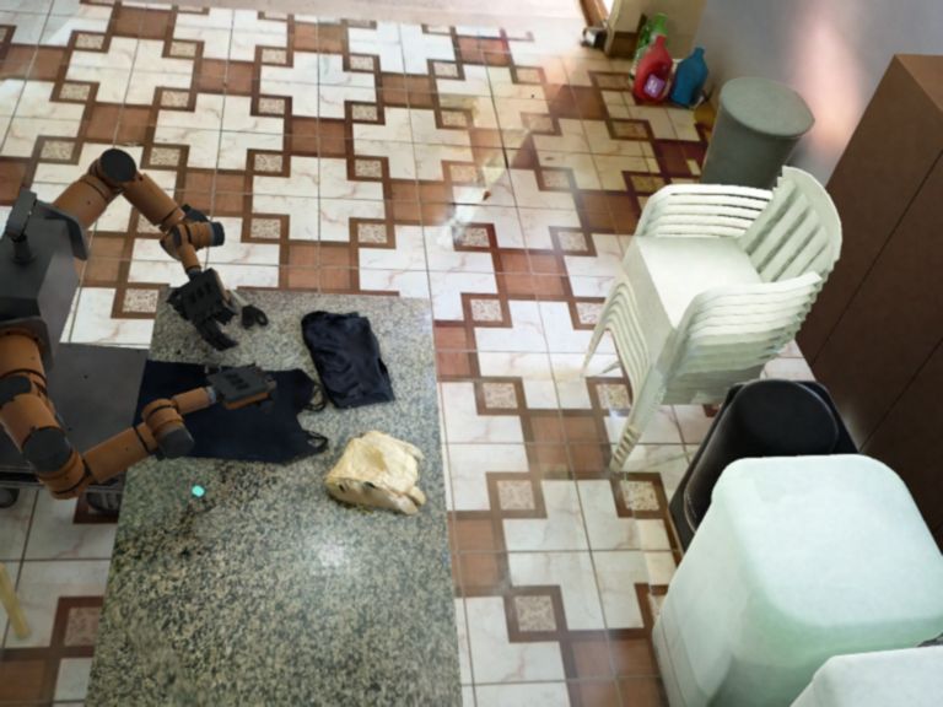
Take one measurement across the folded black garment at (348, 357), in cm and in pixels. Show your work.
Actual span ≈ 21.8 cm
Opposite edges: (315, 368), (379, 347)
Span in the image = sqrt((379 - 315)^2 + (368 - 347)^2) = 67 px
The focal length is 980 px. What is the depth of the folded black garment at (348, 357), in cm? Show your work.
Distance from the camera = focal length * actual span / span in the image = 980 * 21.8 / 67 = 318.9 cm
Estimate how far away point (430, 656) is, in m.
2.430
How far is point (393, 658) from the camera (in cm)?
241.2
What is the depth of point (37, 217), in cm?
306.4
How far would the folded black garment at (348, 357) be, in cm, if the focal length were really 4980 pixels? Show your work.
Distance from the camera = focal length * actual span / span in the image = 4980 * 21.8 / 67 = 1620.4 cm
